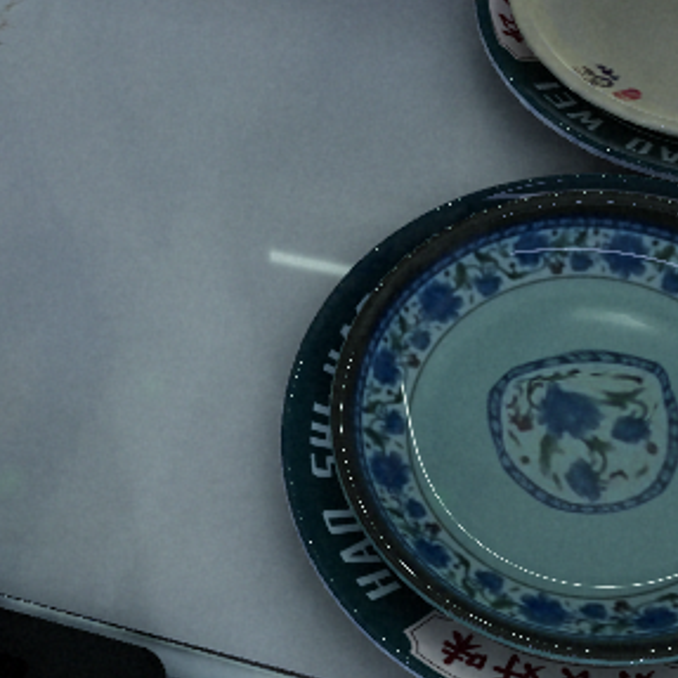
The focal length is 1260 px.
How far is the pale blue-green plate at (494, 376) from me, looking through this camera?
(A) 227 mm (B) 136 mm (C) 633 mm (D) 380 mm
(D)
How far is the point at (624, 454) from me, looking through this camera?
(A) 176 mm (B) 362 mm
(B)
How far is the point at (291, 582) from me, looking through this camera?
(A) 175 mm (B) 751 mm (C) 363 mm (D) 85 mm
(C)
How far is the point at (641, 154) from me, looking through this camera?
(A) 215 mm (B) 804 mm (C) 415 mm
(C)
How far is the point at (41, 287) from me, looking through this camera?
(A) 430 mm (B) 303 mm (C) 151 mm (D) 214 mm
(A)
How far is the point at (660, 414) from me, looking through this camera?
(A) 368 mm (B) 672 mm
(A)
